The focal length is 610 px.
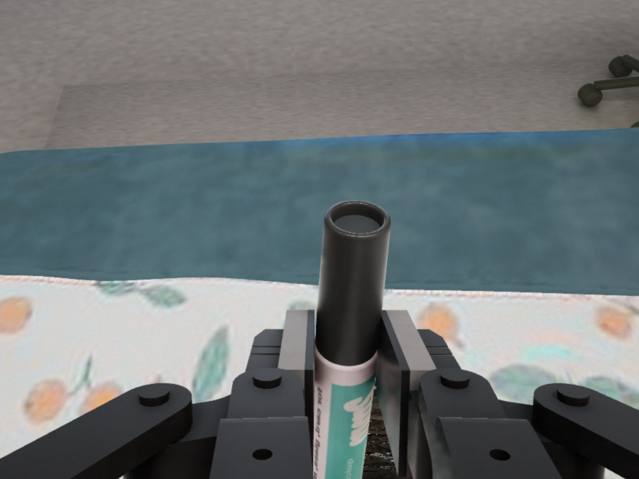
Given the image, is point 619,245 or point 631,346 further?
point 619,245

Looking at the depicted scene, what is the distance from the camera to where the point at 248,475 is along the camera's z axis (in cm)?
7.2

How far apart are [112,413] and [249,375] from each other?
2.4 centimetres

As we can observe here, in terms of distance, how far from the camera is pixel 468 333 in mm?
342

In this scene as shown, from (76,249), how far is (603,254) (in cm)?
32.5

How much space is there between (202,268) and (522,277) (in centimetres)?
19.1

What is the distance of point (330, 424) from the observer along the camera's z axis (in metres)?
0.157

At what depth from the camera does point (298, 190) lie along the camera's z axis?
414 mm

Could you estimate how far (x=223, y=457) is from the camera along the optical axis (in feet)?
0.247

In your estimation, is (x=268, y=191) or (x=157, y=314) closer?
(x=157, y=314)

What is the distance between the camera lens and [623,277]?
369 millimetres

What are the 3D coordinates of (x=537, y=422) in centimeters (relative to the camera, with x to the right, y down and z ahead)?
(3.5, 3.0, 10.1)

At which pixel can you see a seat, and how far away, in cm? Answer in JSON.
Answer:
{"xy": [624, 69], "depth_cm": 178.2}

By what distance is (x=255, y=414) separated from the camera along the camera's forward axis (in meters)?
0.095

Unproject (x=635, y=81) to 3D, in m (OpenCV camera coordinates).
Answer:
(0.848, -0.424, 1.660)

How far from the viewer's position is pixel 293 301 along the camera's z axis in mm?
354

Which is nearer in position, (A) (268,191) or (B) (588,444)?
(B) (588,444)

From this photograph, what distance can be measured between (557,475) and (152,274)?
321mm
